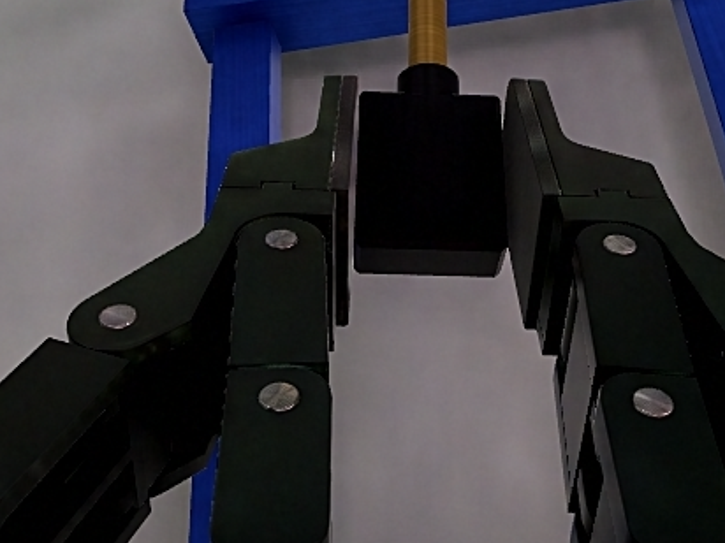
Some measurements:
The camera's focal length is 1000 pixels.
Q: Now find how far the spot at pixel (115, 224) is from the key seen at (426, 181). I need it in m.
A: 0.156 m.
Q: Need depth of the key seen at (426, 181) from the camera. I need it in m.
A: 0.160 m.
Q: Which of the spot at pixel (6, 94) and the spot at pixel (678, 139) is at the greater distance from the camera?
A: The spot at pixel (6, 94).
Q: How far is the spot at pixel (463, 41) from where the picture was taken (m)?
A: 0.303 m.
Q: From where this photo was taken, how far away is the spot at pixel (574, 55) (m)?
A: 0.292 m.
